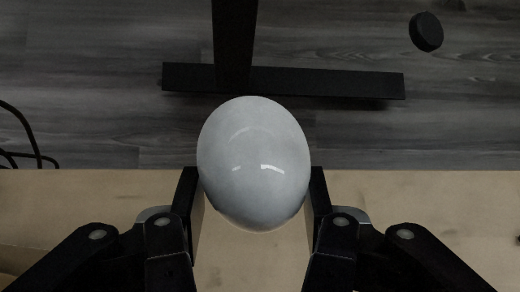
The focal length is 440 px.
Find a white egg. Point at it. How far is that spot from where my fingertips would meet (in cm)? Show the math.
Where the fingertips would meet: at (253, 185), depth: about 18.4 cm
White egg: at (240, 175), depth: about 14.9 cm
Ahead = object depth - fingertip depth = 14.9 - 18.4 = -3.5 cm
Right of the fingertips: about -0.4 cm
Down from the fingertips: about -0.6 cm
Total distance = sqrt(ahead^2 + right^2 + down^2) = sqrt((-3.5)^2 + (-0.4)^2 + (-0.6)^2) = 3.6 cm
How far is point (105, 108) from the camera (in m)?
1.23
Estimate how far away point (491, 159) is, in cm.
129.9
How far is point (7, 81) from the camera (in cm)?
121.9
